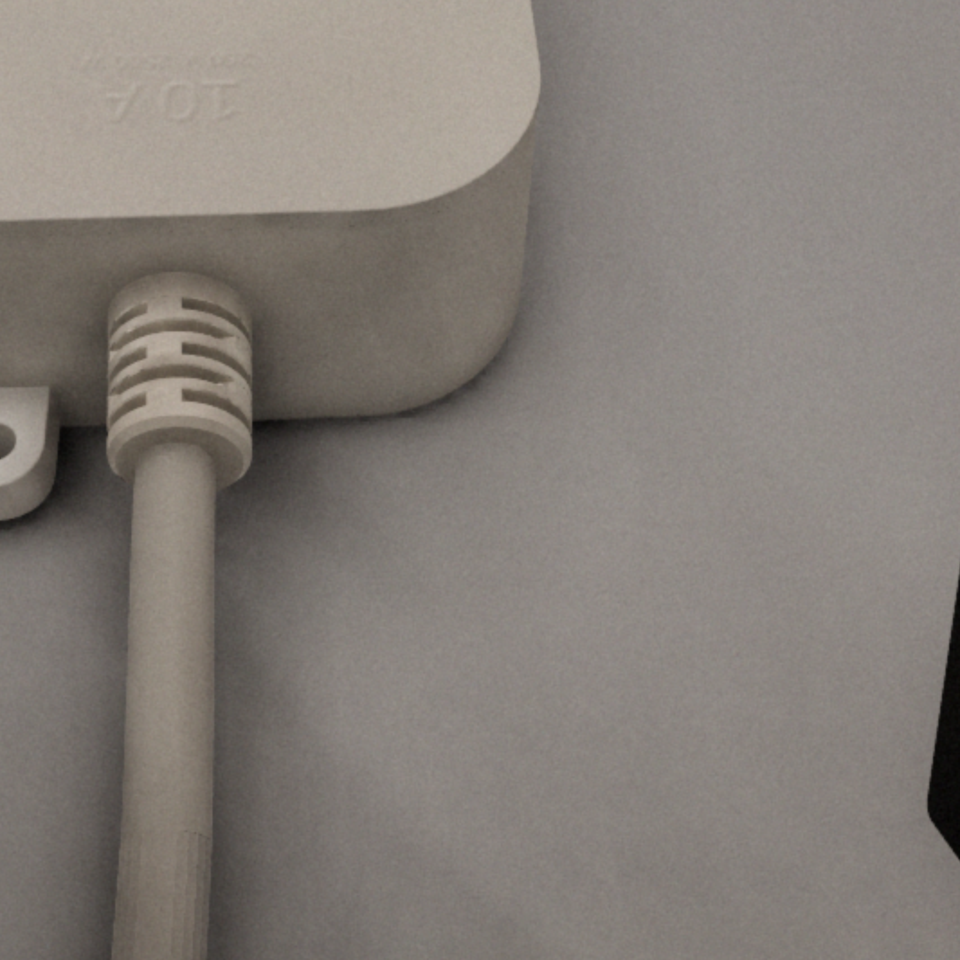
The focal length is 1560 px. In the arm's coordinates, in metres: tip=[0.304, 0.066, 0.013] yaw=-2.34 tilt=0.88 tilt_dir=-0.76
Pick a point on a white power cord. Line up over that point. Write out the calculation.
White power cord: pixel (177, 890)
Where the gripper would land: (324, 913)
Gap right in the picture ≈ -0.011 m
Gap up in the picture ≈ -0.003 m
Picture right, in the arm's axes = (cos(yaw), sin(yaw)) = (cos(-2.34), sin(-2.34)) = (-0.696, -0.718)
Picture up, in the arm's axes = (-sin(yaw), cos(yaw)) = (0.718, -0.696)
Move = gap right · picture right + gap up · picture up = -0.011 · (-0.696, -0.718) + (-0.003) · (0.718, -0.696) = (0.006, 0.010) m
New position = tip + move = (0.304, 0.066) + (0.006, 0.010) = (0.310, 0.076) m
Distance to move = √(0.006² + 0.010²) = 0.012 m
Lined up before the move (within 0.02 m)? 0.012 < 0.02, so yes
